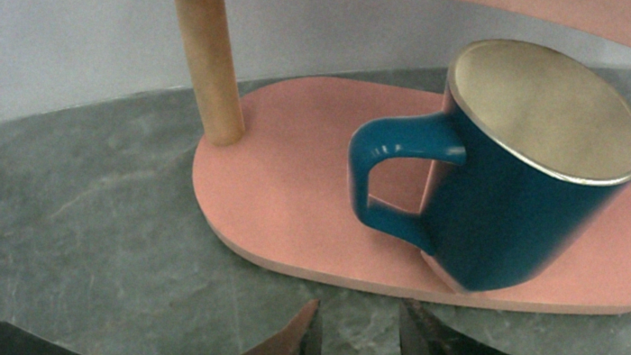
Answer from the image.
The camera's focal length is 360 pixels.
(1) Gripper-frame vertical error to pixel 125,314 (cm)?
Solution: 7.8 centimeters down.
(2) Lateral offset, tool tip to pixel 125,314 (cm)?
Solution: 14.6 centimeters to the left.
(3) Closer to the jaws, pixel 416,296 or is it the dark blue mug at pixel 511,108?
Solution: Pixel 416,296.
